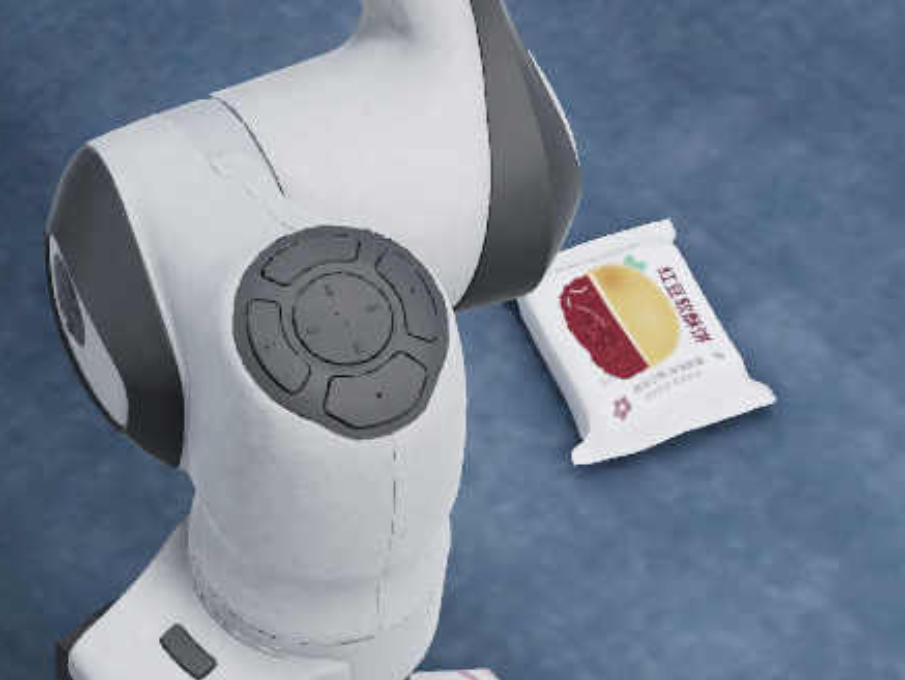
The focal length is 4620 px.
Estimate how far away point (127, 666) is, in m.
1.550
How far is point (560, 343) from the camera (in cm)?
187.1
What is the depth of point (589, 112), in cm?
195.7
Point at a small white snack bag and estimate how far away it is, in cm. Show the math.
Location: (649, 370)
Edge pixels: (551, 369), (711, 311)
Span in pixels = √((711 − 551)² + (369 − 311)²) = 170 px
True span ≈ 7.1 cm
Depth = focal length × true span ÷ span in pixels = 4620 × 7.1 ÷ 170 = 193.0 cm
